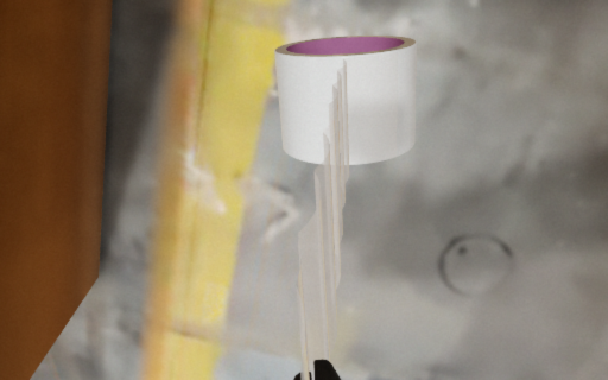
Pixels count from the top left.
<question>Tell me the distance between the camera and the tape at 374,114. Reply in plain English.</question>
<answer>The picture puts the tape at 374,114 at a depth of 0.338 m.</answer>
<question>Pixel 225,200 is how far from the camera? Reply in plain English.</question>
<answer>The depth at pixel 225,200 is 0.640 m.</answer>
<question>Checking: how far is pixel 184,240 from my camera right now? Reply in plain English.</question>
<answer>Pixel 184,240 is at a depth of 0.670 m.</answer>
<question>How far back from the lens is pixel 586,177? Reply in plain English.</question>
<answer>Pixel 586,177 lies at roughly 0.582 m from the camera.</answer>
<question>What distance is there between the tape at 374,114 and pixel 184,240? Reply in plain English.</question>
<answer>A straight line from the tape at 374,114 to pixel 184,240 would be 0.407 m long.</answer>
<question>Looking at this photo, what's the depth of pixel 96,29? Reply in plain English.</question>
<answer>The depth of pixel 96,29 is 0.522 m.</answer>
